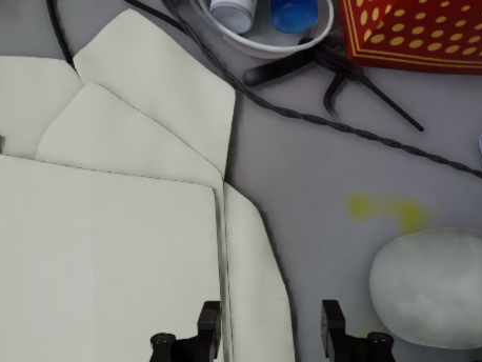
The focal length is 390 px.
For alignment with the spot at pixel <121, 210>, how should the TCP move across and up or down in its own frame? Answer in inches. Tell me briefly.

You'd move 4.1 inches left and 0.8 inches up.

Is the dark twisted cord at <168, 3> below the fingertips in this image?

No.

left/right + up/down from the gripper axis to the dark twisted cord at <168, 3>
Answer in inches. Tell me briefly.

You'd move 3.3 inches left and 6.7 inches up.

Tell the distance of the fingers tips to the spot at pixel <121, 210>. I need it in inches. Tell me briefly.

I'd put it at 5.9 inches.

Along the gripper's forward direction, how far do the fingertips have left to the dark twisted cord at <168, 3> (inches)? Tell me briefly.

7.6 inches or so.

